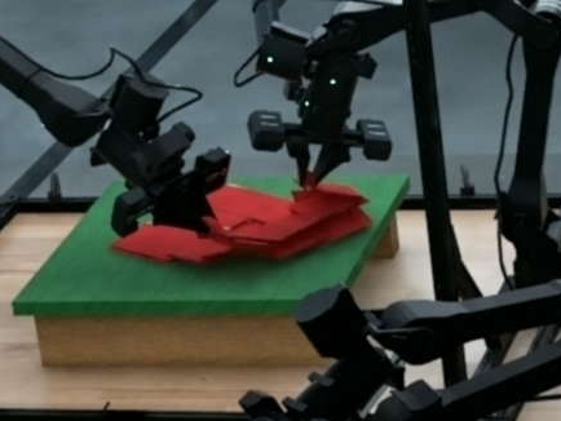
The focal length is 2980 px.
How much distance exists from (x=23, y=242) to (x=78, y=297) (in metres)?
0.53

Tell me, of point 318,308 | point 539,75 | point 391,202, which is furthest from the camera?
point 391,202

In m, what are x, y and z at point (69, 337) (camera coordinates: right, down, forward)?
(-0.278, 0.167, 3.909)

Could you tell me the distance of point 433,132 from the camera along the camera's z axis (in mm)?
3452

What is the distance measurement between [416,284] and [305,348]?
0.929ft

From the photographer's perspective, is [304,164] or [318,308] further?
[304,164]

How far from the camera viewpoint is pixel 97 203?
420.0 cm

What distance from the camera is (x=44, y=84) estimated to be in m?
3.95

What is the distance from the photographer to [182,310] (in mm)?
3828

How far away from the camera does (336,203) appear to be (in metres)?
3.96

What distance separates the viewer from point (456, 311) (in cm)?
328.1

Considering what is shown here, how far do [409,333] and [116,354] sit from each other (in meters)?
0.75

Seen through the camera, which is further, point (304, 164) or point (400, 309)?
point (304, 164)

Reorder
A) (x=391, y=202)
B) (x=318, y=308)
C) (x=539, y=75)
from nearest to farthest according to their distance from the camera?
(x=318, y=308) → (x=539, y=75) → (x=391, y=202)

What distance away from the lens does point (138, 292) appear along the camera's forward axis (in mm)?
3866

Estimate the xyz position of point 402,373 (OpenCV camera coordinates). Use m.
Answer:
(0.135, 0.181, 3.292)

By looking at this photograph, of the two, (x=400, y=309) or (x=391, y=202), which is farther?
(x=391, y=202)

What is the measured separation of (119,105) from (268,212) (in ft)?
0.94

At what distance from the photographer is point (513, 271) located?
12.785 ft

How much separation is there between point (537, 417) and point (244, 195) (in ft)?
2.27

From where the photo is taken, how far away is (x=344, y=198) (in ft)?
13.04

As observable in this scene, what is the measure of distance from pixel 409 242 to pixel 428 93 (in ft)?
2.59

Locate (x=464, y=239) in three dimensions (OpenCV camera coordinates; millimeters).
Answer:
(259, 41, 4186)
